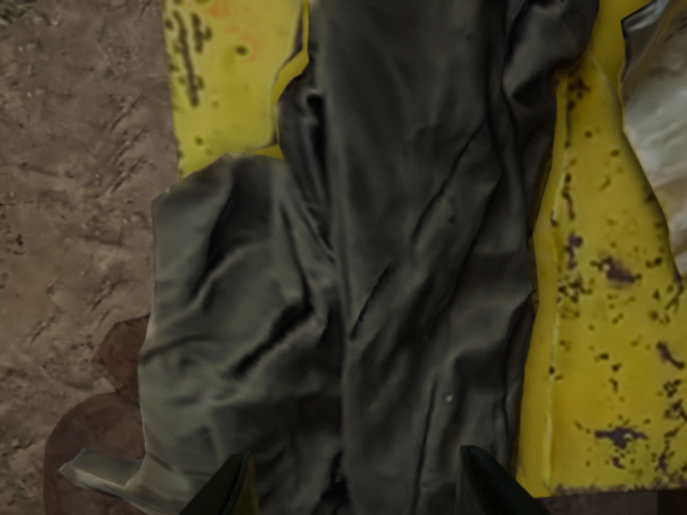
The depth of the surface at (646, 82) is 257 mm.
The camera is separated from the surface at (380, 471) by 269 mm.
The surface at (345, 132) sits 252 mm from the camera.
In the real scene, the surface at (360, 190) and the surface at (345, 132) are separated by 26 mm, point to point.
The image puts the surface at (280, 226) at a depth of 256 mm.
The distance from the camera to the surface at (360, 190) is 255 mm.
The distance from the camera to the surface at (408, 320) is 262 mm.
